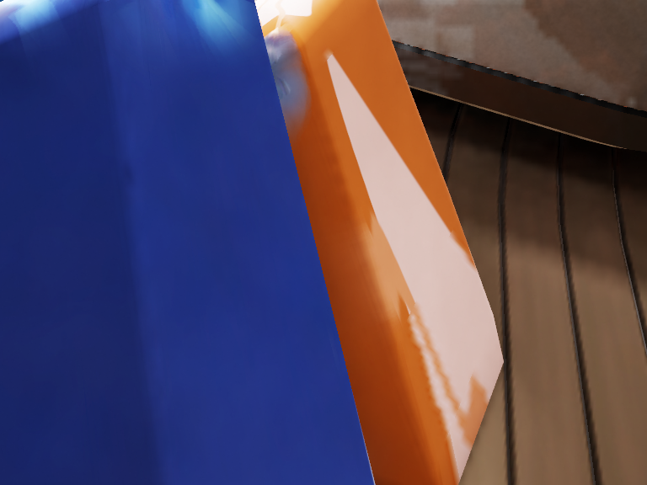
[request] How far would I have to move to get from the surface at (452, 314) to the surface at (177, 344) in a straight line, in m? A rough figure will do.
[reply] 0.26
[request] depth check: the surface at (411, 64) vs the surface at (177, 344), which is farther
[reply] surface at (411, 64)
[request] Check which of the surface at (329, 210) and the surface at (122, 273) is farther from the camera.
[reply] surface at (329, 210)
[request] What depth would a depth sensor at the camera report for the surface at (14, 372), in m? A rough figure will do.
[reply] 0.34
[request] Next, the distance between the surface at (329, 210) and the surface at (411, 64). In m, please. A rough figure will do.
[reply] 0.36
